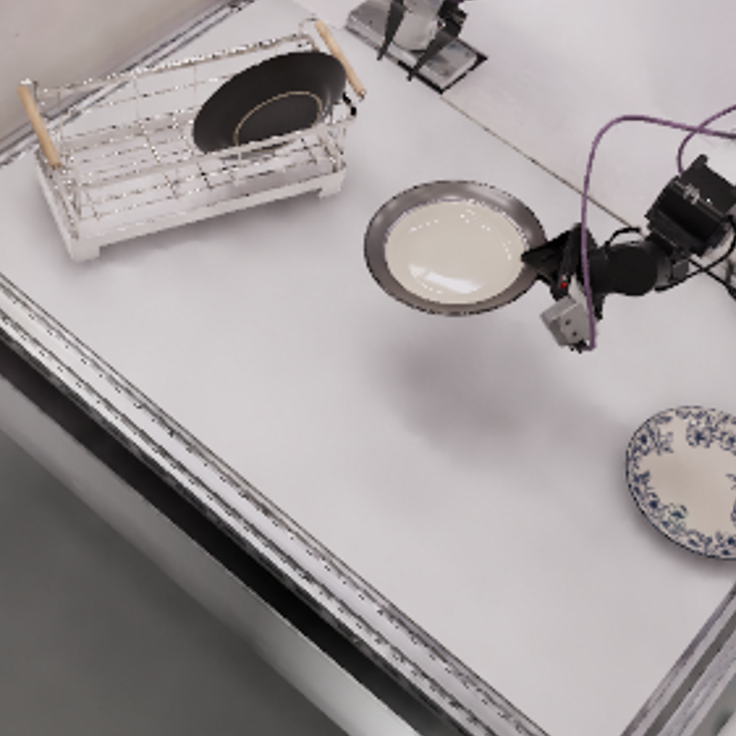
Distance of the spot at (307,145) relative to the wire dish rack at (265,142)?
(A) 0.27 meters
(B) 0.14 meters
(C) 0.19 meters
C
Distance of the spot at (559,425) from the lens?
(A) 7.47 meters
(B) 3.71 meters
(C) 1.85 meters
(D) 15.01 meters
C
Could you estimate how far the spot at (404,113) is from the camera?
(A) 2.13 meters
(B) 0.82 meters
(C) 3.44 meters
(D) 1.32 meters
A
Along the camera's optical axis, how much farther is the spot at (11,601) than the spot at (22,221)?
(A) 0.24 meters
(B) 0.49 meters
B
Depth reading at the wire dish rack at (265,142)?
(A) 7.83 meters
(B) 1.85 meters
(C) 16.11 meters
(D) 3.81 meters
B
